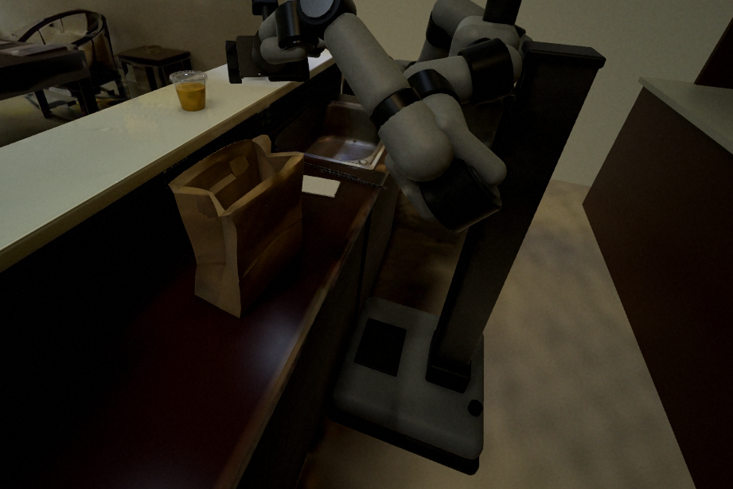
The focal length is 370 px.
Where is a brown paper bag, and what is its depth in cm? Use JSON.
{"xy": [252, 232], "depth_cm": 61.2}
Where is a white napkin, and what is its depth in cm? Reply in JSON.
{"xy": [329, 189], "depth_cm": 106.1}
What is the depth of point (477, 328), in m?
1.057
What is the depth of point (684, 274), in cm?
144.3
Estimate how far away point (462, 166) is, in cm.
41.3
